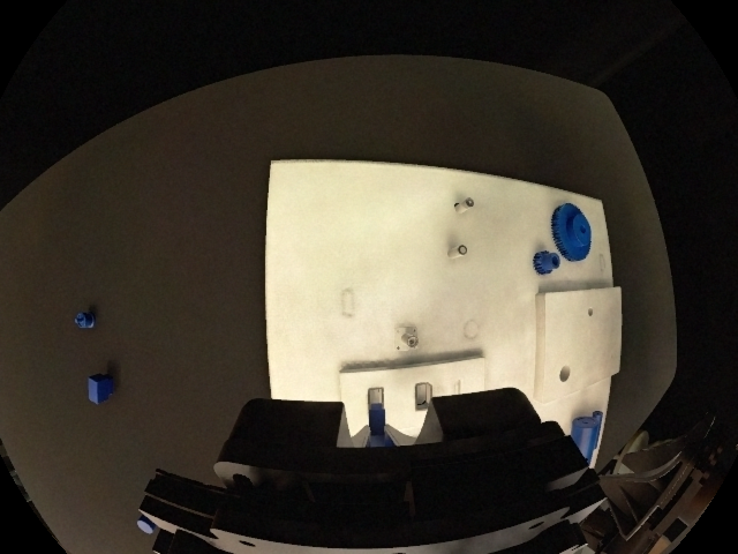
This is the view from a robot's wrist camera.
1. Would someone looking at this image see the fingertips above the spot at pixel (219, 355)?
No
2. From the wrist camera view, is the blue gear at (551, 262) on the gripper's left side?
No
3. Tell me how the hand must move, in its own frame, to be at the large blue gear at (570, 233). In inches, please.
Right: 7.9 in, up: 3.7 in and forward: 4.9 in
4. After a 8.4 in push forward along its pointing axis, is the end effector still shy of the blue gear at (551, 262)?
No
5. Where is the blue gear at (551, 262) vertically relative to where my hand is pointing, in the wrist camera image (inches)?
Up: 2.8 in
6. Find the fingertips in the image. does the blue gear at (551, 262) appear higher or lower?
Higher
